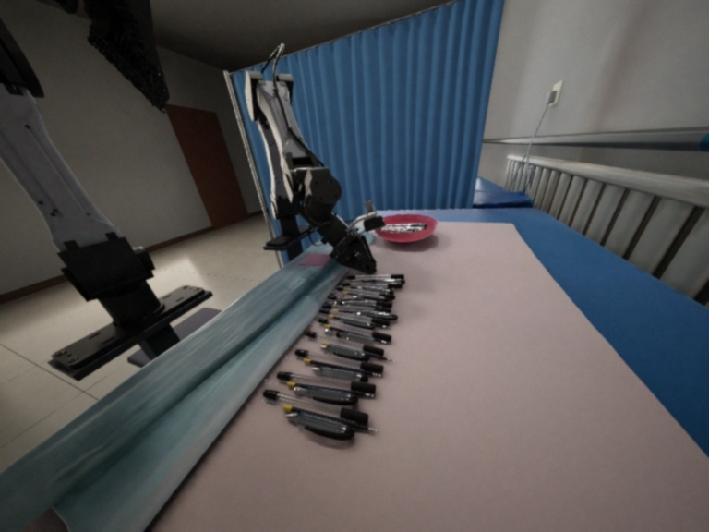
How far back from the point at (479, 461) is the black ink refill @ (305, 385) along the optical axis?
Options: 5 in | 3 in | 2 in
3 in
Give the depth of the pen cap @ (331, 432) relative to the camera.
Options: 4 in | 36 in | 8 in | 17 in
8 in
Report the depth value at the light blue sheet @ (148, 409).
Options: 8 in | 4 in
8 in
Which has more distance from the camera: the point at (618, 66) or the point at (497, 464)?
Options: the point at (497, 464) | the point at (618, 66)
the point at (618, 66)
